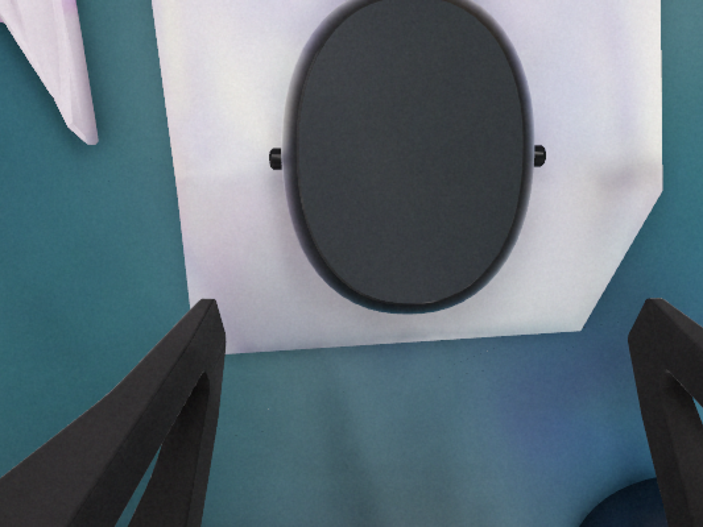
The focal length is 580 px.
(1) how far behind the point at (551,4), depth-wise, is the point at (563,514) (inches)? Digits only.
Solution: 1.2
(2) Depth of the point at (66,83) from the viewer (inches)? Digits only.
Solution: 6.9
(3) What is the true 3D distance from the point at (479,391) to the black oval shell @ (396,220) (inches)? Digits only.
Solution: 2.9
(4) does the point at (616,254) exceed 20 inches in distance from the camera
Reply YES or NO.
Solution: NO.
